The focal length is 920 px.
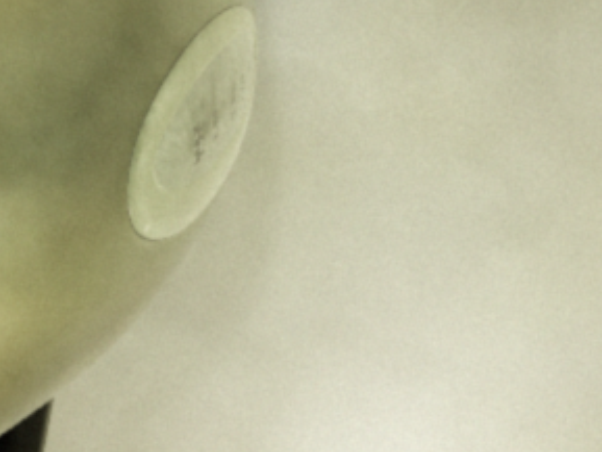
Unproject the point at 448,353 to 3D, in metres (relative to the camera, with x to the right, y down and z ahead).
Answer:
(0.057, 0.049, 0.362)

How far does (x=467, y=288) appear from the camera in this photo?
35.1 cm

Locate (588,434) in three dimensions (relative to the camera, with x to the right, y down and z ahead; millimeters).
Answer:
(115, 84, 378)

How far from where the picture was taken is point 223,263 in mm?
345

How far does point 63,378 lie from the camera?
172 mm

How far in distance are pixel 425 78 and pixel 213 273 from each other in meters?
0.11

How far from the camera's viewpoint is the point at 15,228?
13.6 centimetres

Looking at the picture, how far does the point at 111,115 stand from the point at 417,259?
205 millimetres

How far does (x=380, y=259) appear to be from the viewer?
34.5 centimetres

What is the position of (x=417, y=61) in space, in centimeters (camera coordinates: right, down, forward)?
(3.9, -5.5, 31.5)

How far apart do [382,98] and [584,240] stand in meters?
0.09

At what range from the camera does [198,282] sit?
0.35 meters

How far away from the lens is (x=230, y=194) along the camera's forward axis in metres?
0.33

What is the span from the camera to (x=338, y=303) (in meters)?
0.35

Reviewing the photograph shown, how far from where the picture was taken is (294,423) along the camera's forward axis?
376 mm
